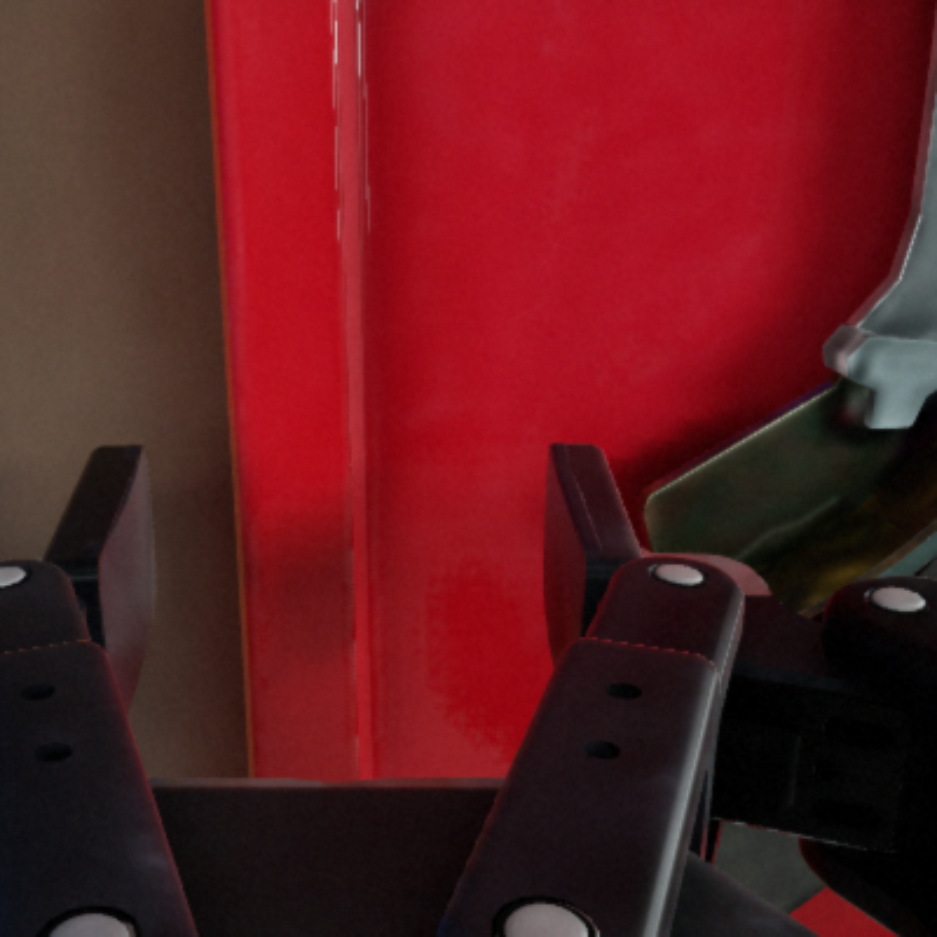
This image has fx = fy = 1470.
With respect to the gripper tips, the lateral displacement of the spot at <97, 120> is 3.5 cm left.
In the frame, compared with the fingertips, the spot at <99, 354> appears higher.
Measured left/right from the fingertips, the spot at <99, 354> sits 3.6 cm left.
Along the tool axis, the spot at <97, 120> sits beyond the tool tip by 3.4 cm.
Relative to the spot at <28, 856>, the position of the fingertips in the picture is higher.
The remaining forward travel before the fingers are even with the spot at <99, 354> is 3.3 cm.
